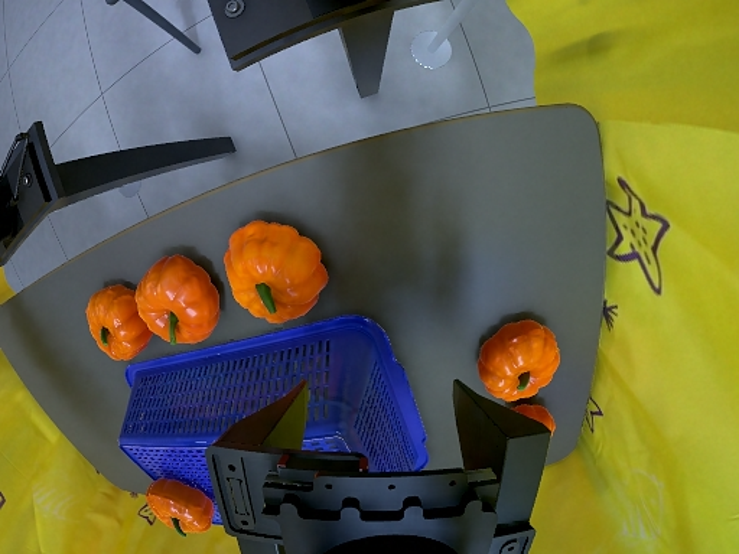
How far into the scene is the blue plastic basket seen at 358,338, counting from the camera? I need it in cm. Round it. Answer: That's 28 cm.
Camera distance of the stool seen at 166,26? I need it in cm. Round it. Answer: It's 55 cm away.
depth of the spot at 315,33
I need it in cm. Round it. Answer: Somewhere near 19 cm.
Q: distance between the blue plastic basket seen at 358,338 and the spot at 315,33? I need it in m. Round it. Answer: Approximately 0.25 m.
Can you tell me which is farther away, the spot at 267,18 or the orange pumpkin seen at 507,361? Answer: I'd go with the orange pumpkin seen at 507,361.
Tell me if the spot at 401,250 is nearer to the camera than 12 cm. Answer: No.
